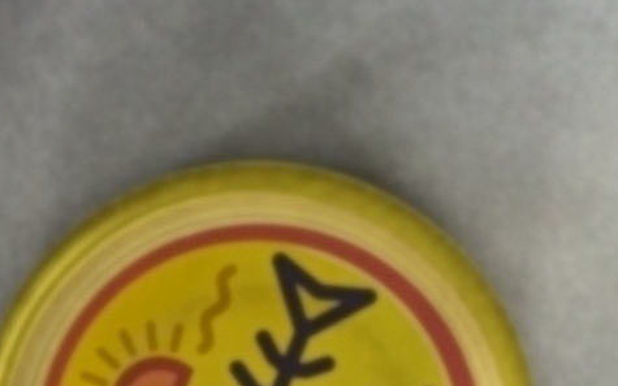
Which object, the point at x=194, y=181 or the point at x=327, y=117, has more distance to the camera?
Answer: The point at x=327, y=117.
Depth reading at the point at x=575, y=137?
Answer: ~8.9 in.
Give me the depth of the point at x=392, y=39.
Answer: ~8.8 in.
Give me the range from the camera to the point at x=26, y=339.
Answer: ~7.4 in.
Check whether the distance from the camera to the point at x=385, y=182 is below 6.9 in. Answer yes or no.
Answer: No.
